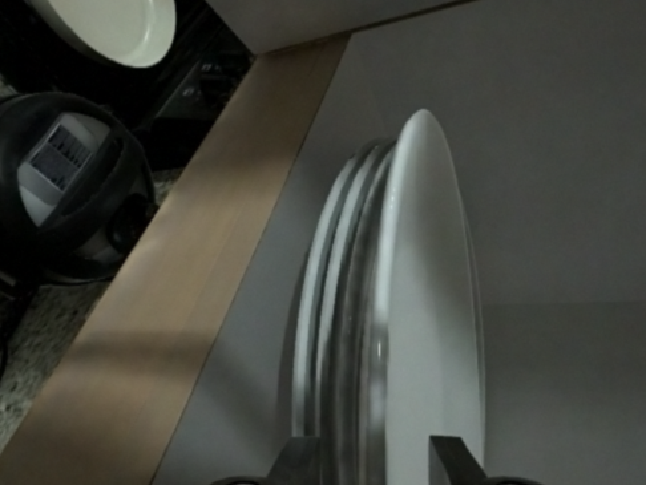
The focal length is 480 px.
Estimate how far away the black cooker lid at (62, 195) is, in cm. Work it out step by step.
Actual size ≈ 21.7 cm
Opposite edges: (29, 94), (91, 280)
Size in pixels = √((91 − 29)² + (280 − 94)²) = 196 px
Distance from the camera = focal length × actual size ÷ size in pixels = 480 × 21.7 ÷ 196 = 53.1 cm
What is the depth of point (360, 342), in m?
0.167
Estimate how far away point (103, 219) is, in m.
0.552
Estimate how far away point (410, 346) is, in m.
0.217
